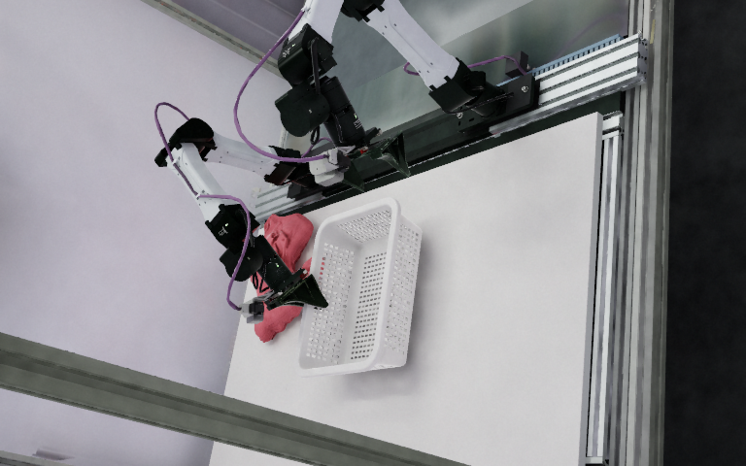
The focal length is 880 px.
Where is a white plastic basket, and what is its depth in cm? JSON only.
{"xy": [375, 361], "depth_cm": 163.8}
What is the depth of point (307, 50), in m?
1.404
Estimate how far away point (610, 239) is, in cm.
148.2
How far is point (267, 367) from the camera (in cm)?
212.3
